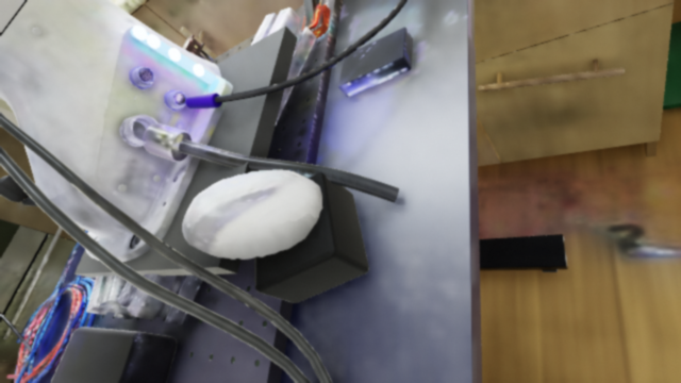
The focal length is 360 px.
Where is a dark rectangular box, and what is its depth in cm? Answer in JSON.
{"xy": [372, 66], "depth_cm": 30.6}
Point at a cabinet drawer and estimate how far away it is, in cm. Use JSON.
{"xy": [530, 84], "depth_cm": 63.6}
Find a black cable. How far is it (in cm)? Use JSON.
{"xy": [265, 89], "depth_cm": 27.4}
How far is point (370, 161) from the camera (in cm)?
28.4
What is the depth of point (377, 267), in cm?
24.0
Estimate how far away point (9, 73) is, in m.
0.257
